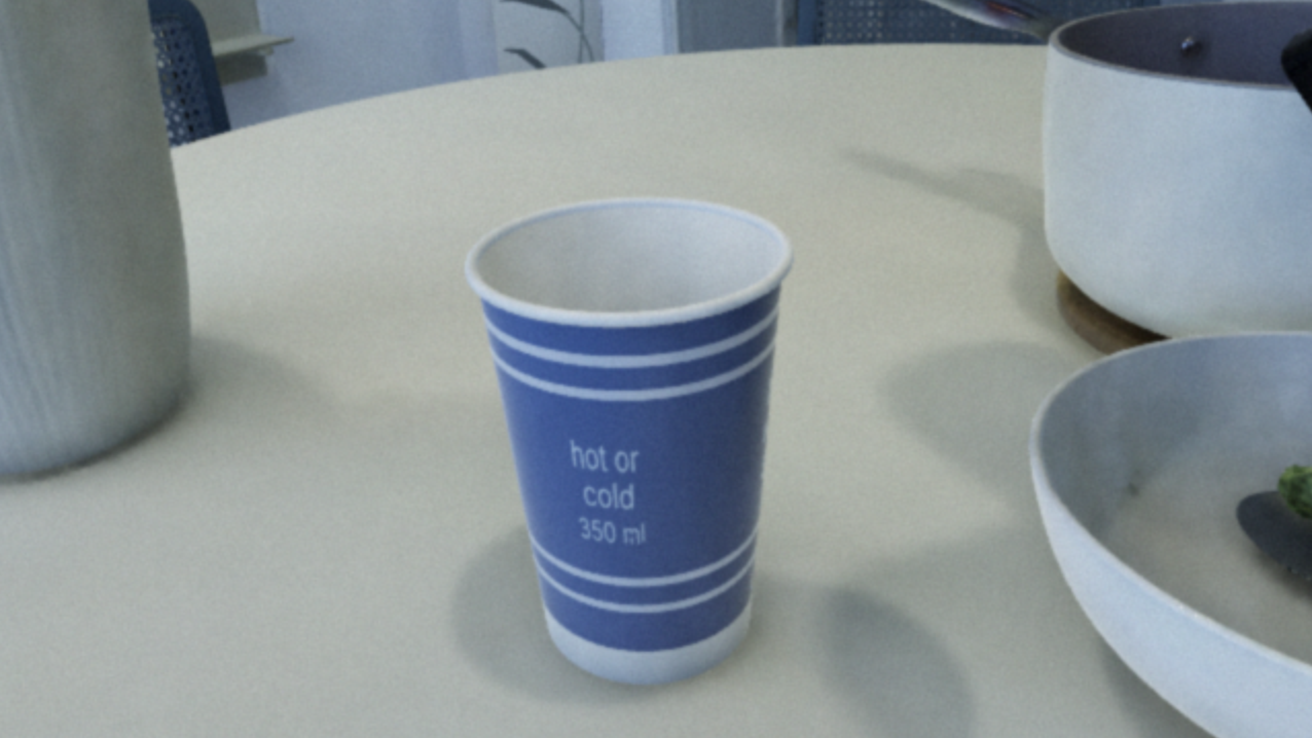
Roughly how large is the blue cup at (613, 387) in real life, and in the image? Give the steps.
Physical size: about 13.3 cm
Opposite edges: (579, 667), (637, 197)
Size in pixels = sqrt((637 - 579)^2 + (667 - 197)^2) = 474 px
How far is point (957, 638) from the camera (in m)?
0.322
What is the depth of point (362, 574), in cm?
36.7
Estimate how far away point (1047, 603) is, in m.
0.334
